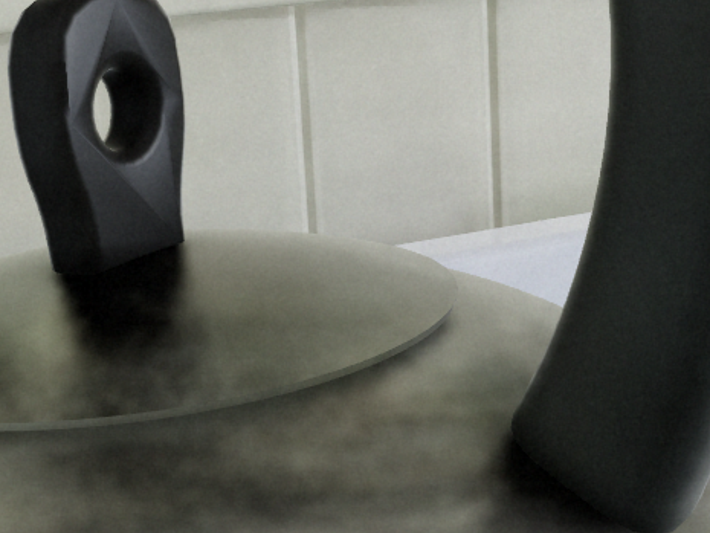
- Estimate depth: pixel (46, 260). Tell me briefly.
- Roughly 15.2 cm.
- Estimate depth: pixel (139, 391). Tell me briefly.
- Roughly 11.8 cm.
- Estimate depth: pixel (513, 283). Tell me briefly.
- Roughly 42.1 cm.
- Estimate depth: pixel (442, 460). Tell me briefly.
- Roughly 11.7 cm.
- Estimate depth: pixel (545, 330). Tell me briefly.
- Roughly 14.9 cm.
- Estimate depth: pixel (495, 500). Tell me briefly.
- Roughly 11.4 cm.
